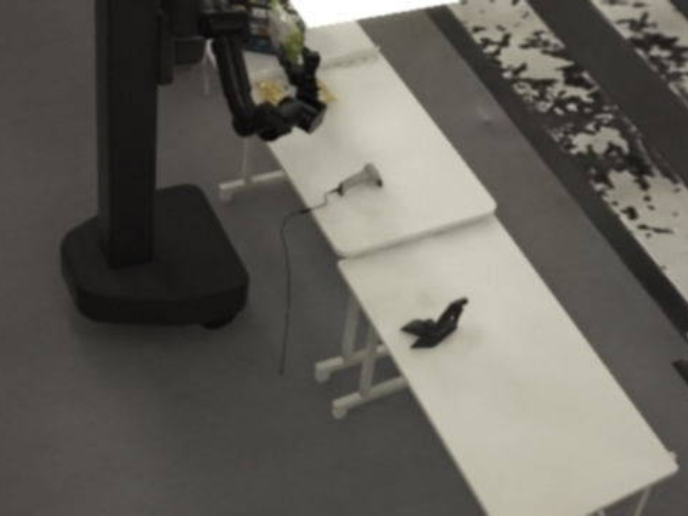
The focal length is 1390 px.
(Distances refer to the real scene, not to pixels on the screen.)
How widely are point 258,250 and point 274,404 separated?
2.519 ft

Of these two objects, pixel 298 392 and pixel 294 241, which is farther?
pixel 294 241

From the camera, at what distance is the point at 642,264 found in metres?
5.58

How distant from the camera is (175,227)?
5044 millimetres

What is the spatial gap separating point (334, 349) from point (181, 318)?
595 mm

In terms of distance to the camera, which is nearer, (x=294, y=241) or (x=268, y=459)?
(x=268, y=459)

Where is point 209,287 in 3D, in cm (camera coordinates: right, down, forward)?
(-46.7, 10.2, 484.9)

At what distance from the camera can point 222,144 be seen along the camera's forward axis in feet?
19.15

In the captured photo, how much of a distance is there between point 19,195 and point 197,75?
106.5 centimetres

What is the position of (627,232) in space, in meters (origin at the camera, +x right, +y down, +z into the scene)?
(1.167, -0.103, 5.708)

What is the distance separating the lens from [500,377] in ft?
13.56

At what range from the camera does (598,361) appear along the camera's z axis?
13.841ft

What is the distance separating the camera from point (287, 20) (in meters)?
4.50

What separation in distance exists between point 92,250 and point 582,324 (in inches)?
73.49

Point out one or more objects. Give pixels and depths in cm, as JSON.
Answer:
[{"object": "green silver snack bag", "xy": [278, 32], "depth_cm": 451.8}, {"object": "light grey barcode scanner", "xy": [370, 172], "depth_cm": 455.6}, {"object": "black scanner stand", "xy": [432, 328], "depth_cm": 417.2}]

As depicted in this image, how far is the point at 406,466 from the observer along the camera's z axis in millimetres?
4754

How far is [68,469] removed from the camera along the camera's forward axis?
460.6 cm

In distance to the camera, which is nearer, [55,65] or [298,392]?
[298,392]
